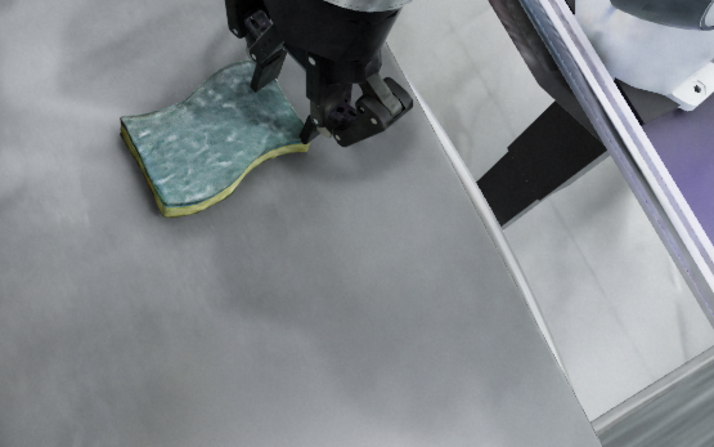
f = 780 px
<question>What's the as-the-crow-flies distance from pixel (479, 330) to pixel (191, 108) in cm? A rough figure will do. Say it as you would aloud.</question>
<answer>twenty-five centimetres</answer>
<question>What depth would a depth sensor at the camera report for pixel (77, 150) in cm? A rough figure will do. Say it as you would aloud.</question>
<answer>fifty-one centimetres</answer>
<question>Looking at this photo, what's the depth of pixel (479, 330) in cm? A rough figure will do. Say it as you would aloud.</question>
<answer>fifty-four centimetres</answer>
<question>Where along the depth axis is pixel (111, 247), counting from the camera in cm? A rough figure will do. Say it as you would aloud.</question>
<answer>fifty centimetres</answer>
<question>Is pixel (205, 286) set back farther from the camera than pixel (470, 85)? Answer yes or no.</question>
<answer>no</answer>
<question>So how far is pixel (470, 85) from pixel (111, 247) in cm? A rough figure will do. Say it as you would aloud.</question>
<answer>one hundred twenty-four centimetres</answer>
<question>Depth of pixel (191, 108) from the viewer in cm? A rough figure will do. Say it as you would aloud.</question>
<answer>fifty-one centimetres</answer>
